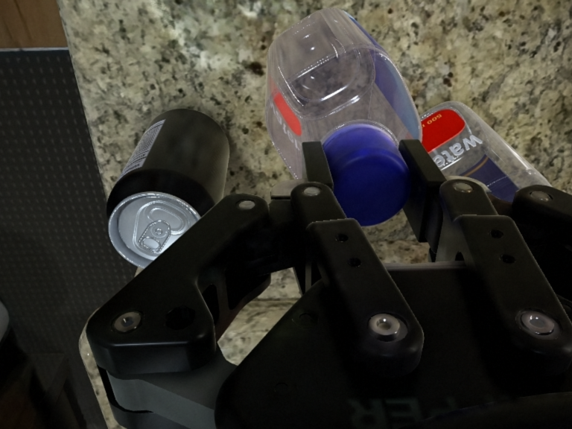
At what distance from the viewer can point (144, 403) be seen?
87mm

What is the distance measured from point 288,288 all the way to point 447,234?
0.832 ft

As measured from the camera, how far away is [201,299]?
3.52 inches

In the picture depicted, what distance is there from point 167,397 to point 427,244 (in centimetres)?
36.0

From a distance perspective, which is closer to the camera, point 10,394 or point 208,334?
point 208,334

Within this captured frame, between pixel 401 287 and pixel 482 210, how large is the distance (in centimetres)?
3.7

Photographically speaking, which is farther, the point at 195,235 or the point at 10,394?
the point at 10,394

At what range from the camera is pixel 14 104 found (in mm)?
1259

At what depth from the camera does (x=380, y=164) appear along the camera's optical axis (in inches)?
5.74

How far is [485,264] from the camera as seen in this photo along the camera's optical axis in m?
0.091

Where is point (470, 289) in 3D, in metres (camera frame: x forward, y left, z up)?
(0.095, -0.038, -0.015)

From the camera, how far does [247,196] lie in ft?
0.407

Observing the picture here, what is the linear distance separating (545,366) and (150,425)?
0.074 meters

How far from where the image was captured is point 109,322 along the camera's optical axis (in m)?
0.084

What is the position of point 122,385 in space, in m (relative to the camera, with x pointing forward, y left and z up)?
(0.085, 0.031, -0.032)

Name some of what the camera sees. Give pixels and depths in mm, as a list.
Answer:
- transparent bottle [317, 98]: 176 mm

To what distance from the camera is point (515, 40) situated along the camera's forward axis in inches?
12.73

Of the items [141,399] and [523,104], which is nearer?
[141,399]
